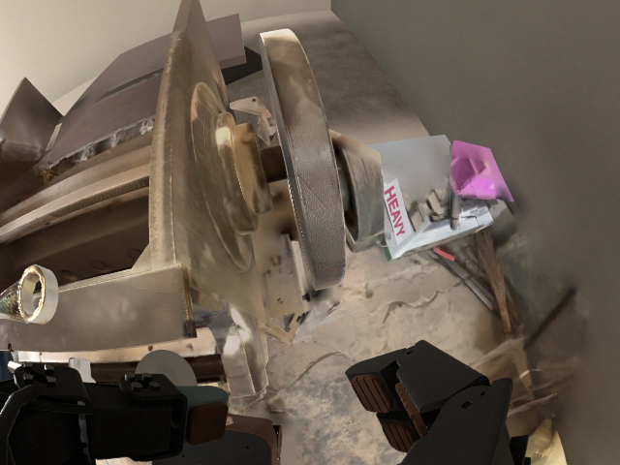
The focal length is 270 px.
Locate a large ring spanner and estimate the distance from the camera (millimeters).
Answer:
(17, 300), 114 millimeters

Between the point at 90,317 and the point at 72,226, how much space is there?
1.033 ft

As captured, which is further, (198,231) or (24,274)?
(198,231)

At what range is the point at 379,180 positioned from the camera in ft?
2.716

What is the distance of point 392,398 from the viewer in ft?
0.275

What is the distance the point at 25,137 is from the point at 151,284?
74.1 centimetres

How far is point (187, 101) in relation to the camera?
0.316 metres

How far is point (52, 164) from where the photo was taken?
523mm

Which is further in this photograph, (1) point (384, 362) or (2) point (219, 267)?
(2) point (219, 267)

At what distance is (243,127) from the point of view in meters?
0.416

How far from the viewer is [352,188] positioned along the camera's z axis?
843 millimetres

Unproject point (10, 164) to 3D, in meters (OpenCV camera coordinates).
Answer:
(-0.754, -0.172, 0.373)

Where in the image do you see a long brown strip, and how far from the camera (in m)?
(494, 262), 1.120 m

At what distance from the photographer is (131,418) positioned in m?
0.061

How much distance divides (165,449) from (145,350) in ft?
1.131

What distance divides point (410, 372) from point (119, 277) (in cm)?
25.3

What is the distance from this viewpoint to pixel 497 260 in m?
1.115

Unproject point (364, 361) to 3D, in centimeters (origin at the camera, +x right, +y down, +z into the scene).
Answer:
(2.3, 5.4, 10.4)

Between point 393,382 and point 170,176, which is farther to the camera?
point 170,176
